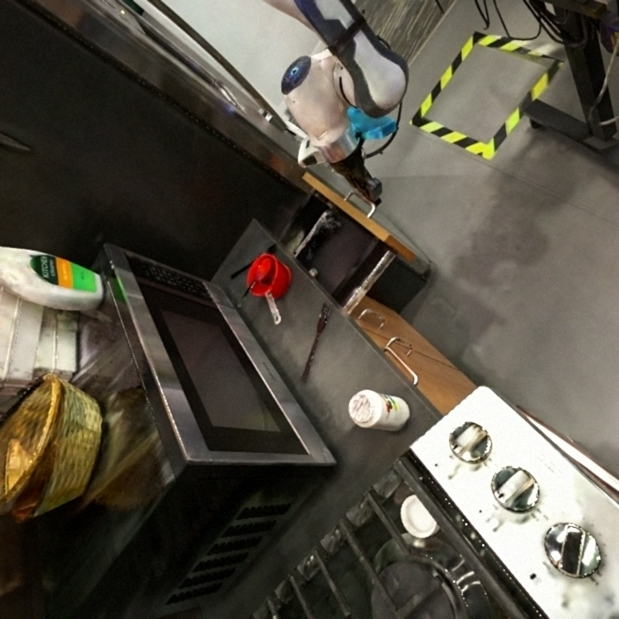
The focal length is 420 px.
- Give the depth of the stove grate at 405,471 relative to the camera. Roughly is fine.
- About 0.54 metres.
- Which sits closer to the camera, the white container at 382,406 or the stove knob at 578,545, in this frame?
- The stove knob.
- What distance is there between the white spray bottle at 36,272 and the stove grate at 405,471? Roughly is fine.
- About 0.65 metres.
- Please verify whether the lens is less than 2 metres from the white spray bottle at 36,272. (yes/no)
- Yes.
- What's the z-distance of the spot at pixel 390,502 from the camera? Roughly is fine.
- About 0.58 metres.
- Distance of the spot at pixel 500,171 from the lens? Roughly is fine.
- About 1.60 metres.
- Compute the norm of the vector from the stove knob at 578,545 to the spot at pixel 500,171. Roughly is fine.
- About 1.48 metres.
